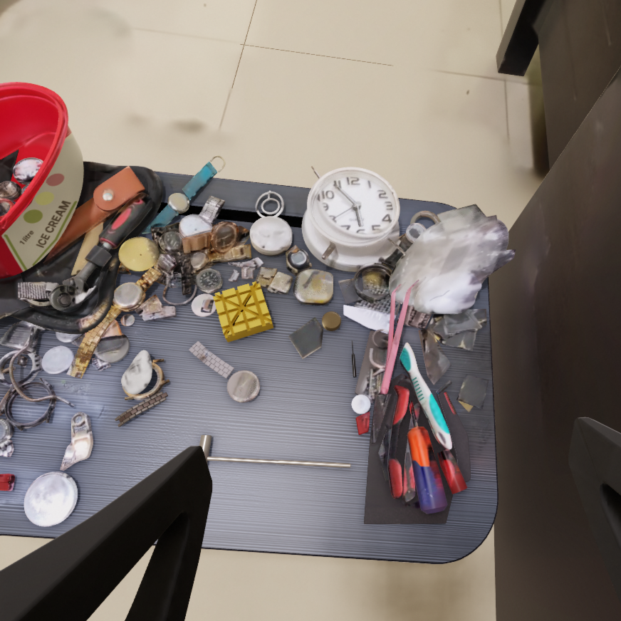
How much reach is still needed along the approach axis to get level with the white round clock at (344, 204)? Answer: 42.7 centimetres
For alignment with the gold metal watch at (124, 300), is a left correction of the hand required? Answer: Yes
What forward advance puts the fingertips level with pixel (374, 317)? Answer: 36.0 centimetres
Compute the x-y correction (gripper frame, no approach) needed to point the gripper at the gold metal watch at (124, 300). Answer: Left: 25.4 centimetres, down: 12.4 centimetres
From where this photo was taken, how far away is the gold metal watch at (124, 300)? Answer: 47.8 centimetres
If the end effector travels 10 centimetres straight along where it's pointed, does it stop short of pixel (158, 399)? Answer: Yes
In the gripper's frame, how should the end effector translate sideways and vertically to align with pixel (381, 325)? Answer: Right: 1.7 centimetres, down: 15.7 centimetres
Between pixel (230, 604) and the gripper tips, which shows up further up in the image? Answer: The gripper tips
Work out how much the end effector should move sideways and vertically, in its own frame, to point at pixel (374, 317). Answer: Right: 1.0 centimetres, down: 15.0 centimetres
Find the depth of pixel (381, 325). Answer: 49.8 centimetres
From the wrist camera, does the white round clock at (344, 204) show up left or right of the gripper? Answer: Left
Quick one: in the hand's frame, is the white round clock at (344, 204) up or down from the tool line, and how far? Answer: Down: 4.3 centimetres
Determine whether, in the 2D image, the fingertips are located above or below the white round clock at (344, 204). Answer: Below
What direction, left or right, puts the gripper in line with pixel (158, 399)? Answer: Left
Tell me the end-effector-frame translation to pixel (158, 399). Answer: Left: 20.6 centimetres, down: 19.9 centimetres, forward: 28.1 centimetres
